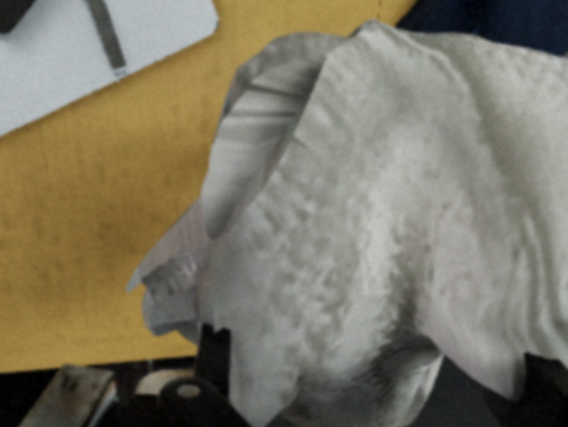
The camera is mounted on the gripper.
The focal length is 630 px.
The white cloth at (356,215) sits 15 centimetres from the camera.
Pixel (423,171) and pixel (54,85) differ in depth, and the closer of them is pixel (423,171).
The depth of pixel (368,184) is 15 centimetres.
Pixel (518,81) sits 15 centimetres from the camera.
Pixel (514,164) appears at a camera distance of 15 centimetres.
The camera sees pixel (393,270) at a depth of 16 centimetres.
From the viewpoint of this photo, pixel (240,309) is 15 centimetres away.
